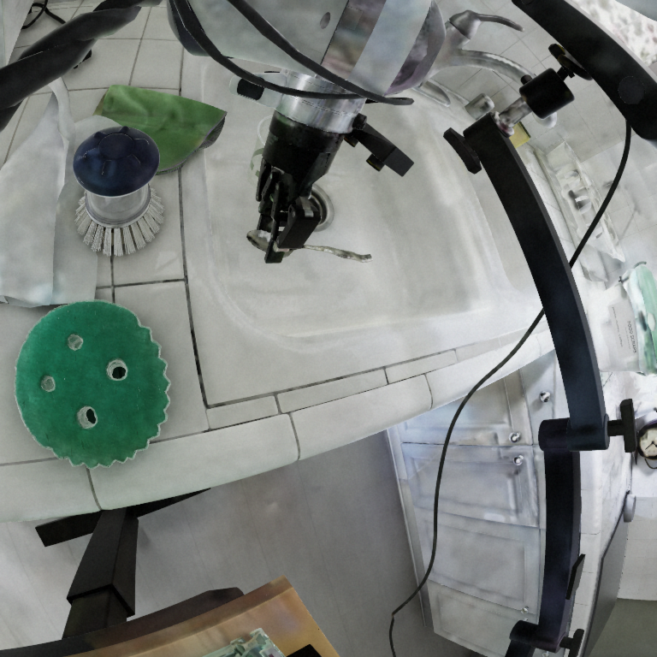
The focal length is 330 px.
As the crow flies, the green scrub sponge at 70,369 to the dish brush at 115,202 is 105 mm.
The distance from the camera to the cabinet door at 469,549 is 1019 mm.
Of the metal spoon at 358,257 and point 97,283, the one with the larger depth is the metal spoon at 358,257.
Of the dish brush at 115,202 and the green scrub sponge at 70,369, the more distant from the viewpoint is the dish brush.
The segment joining the metal spoon at 358,257 and the cabinet door at 469,549 has a length of 1226 mm.
Going straight from point 547,437 to point 571,327 covers 85 mm.
Relative to the camera, point 612,339 sits at a depth of 656 mm.
